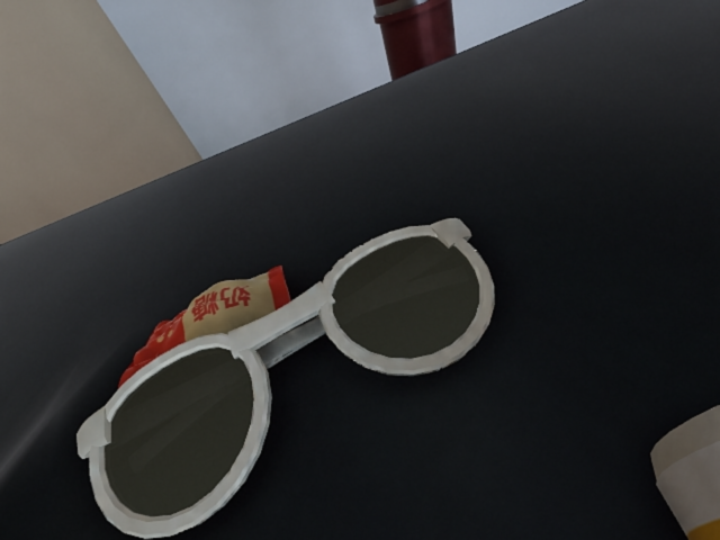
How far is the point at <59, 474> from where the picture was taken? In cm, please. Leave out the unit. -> 8.5
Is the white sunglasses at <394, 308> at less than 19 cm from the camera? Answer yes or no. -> Yes.
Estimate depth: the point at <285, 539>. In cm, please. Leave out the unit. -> 6.5
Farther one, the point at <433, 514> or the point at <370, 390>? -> point at <370, 390>
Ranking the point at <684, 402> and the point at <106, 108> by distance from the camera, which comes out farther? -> point at <106, 108>
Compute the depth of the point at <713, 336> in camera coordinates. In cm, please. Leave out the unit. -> 6.7
